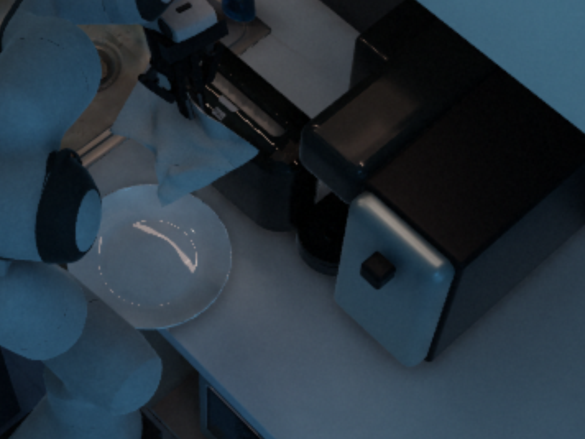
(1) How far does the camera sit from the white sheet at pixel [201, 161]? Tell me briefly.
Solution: 1.9 metres.
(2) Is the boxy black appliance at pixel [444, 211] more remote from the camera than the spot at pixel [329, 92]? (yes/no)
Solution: No.
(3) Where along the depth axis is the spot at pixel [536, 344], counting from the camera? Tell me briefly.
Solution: 2.1 metres, roughly.
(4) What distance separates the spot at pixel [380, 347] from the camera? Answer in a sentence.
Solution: It's about 2.1 metres away.
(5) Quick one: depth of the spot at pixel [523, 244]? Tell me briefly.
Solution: Roughly 2.0 metres from the viewpoint.
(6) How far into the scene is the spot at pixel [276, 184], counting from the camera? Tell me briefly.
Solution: Looks like 2.0 metres.
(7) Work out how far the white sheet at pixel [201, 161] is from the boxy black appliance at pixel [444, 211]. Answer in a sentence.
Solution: I get 0.4 metres.
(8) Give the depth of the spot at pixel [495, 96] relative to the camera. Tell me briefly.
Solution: Around 1.9 metres.
